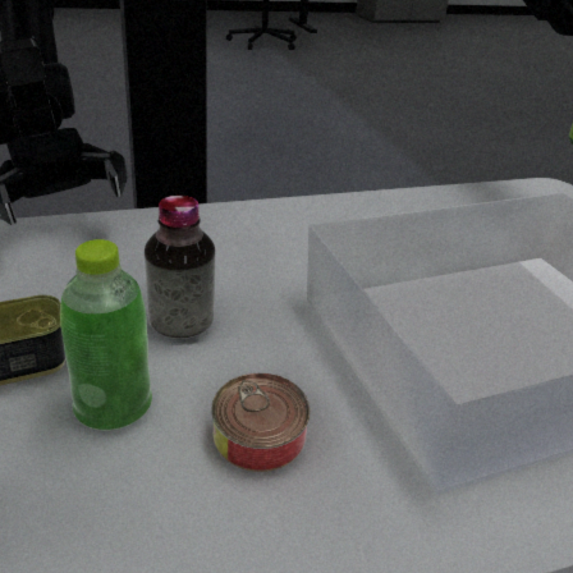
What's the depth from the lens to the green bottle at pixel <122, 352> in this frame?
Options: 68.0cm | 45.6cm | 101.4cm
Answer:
45.6cm
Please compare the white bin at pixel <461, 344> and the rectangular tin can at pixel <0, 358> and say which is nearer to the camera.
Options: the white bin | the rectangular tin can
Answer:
the rectangular tin can
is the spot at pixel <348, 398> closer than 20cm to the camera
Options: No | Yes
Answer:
No
